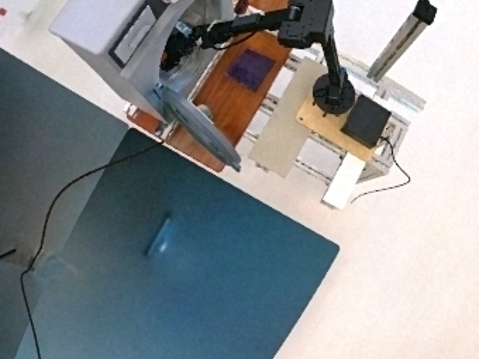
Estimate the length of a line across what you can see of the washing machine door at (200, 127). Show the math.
Real size ≈ 22.8 cm
Endpoints: (162, 90), (240, 166)
Size in pixels = √((240 − 162)² + (166 − 90)²) = 109 px
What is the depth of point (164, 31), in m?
0.608
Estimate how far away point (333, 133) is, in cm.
84.3
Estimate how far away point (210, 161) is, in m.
0.939
